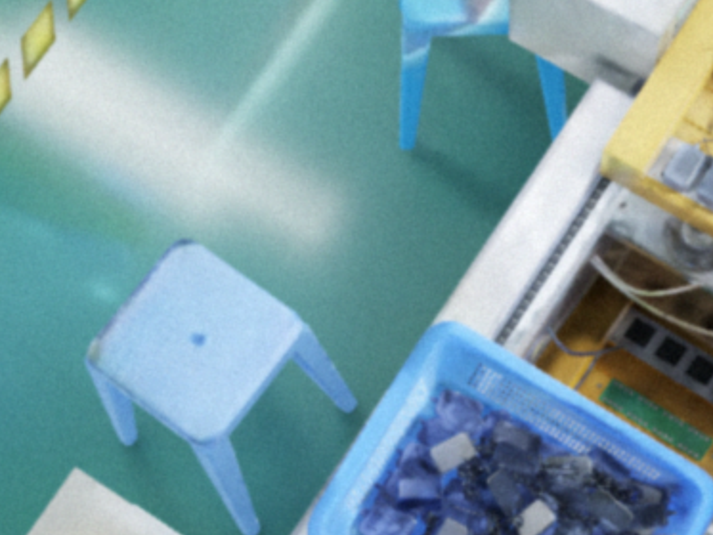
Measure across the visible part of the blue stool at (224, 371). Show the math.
Actual size ≈ 25.1 cm
Edges: (177, 433), (279, 302)
Apparent size = √((279 - 177)² + (433 - 302)²) = 166 px
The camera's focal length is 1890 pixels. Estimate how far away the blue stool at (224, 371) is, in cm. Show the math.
Distance from the camera = focal length × actual size / apparent size = 1890 × 25.1 / 166 = 285.8 cm
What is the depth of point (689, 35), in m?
2.610
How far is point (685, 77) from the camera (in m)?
2.591
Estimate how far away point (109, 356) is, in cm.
286.8
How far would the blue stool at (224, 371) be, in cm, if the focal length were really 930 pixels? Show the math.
Distance from the camera = focal length × actual size / apparent size = 930 × 25.1 / 166 = 140.6 cm
